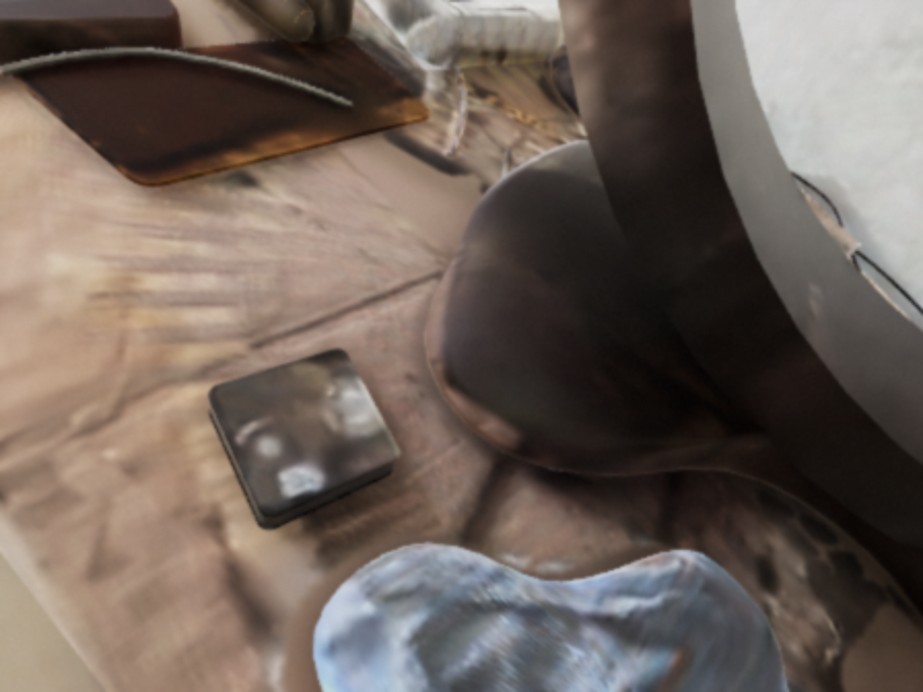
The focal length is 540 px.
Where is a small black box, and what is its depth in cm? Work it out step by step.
Position in the image: (287, 431)
Edges: (272, 366), (335, 500)
Size in the image = sqrt((335 - 272)^2 + (500 - 366)^2) = 148 px
True size: about 4.9 cm
Distance = focal length * true size / size in the image = 540 * 4.9 / 148 = 17.9 cm
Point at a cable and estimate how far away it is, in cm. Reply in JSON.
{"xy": [46, 58], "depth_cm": 21.3}
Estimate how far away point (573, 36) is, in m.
0.155
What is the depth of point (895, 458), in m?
0.207
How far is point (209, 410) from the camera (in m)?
0.177
